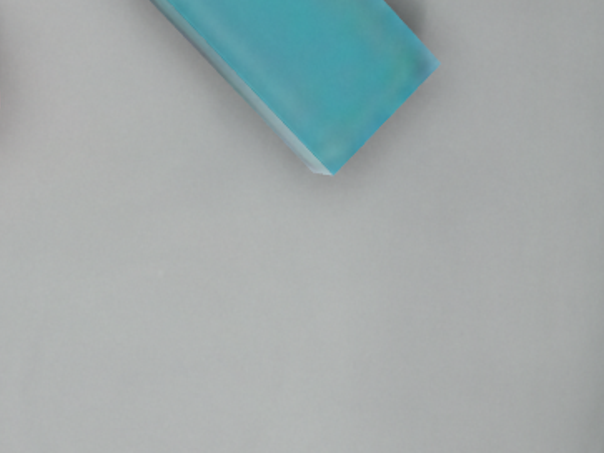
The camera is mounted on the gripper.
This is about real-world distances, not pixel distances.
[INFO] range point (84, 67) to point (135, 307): 50 mm.
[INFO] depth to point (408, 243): 287 mm.
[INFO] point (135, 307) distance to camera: 270 mm.
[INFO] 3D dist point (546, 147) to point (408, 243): 39 mm.
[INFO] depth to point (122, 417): 271 mm.
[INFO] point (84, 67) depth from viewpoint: 262 mm.
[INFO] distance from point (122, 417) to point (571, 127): 118 mm.
